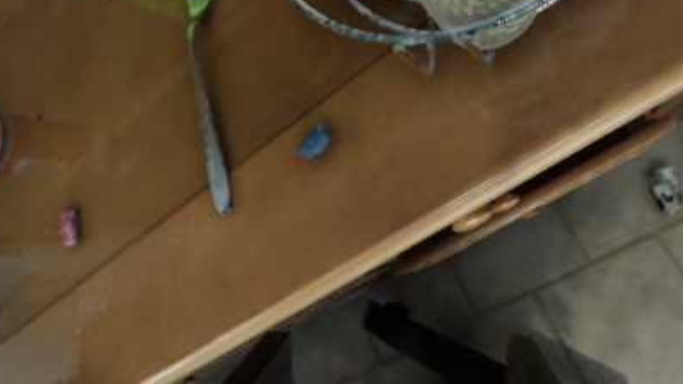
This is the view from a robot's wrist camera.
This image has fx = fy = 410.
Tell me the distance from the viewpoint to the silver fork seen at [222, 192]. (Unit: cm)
25.0
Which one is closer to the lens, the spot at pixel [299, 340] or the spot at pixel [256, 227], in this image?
spot at pixel [256, 227]
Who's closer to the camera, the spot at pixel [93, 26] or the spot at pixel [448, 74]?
spot at pixel [448, 74]
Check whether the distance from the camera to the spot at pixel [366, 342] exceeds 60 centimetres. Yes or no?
yes
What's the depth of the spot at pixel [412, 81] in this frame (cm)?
19.3
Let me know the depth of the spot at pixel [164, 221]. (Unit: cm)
28.0
